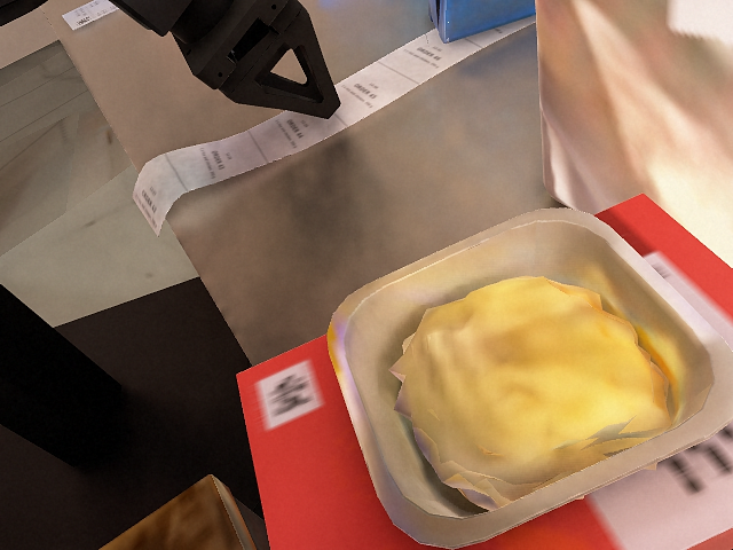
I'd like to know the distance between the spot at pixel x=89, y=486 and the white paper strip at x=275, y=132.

Around 83.5cm

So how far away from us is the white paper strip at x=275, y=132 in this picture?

Around 40.0cm

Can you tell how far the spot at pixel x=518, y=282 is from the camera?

Around 16.1cm

